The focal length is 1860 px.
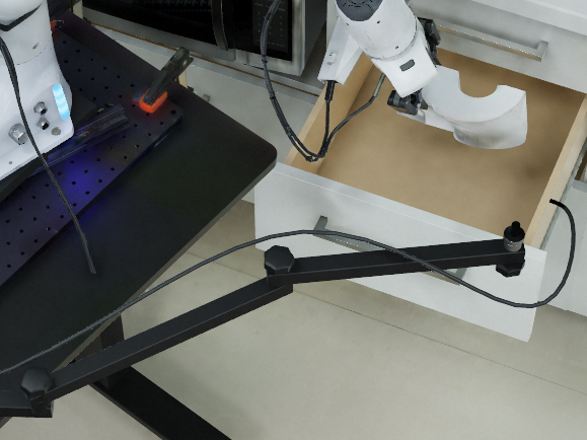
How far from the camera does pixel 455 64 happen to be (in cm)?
312.8

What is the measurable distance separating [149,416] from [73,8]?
81.4 centimetres

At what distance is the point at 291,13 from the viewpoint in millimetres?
3001

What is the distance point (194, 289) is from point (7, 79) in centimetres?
110.3

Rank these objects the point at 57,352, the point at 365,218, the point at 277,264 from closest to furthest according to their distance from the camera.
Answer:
1. the point at 277,264
2. the point at 57,352
3. the point at 365,218

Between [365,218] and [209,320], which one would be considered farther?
[365,218]

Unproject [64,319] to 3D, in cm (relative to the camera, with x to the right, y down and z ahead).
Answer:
(-29.4, 12.8, 238.5)

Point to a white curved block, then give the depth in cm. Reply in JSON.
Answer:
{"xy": [463, 118], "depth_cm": 274.7}

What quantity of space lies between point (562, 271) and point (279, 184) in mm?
662

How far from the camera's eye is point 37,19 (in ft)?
7.690

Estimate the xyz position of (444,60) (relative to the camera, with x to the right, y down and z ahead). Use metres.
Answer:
(0.255, -0.269, 3.133)

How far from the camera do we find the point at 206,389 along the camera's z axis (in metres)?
3.314

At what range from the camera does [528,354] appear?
3359 millimetres

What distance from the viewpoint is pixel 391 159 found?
3.009 meters

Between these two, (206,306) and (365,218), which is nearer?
(206,306)

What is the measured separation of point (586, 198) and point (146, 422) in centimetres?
83.4

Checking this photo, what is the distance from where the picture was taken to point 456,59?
3135 mm

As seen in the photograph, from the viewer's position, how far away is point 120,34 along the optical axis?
3.228 metres
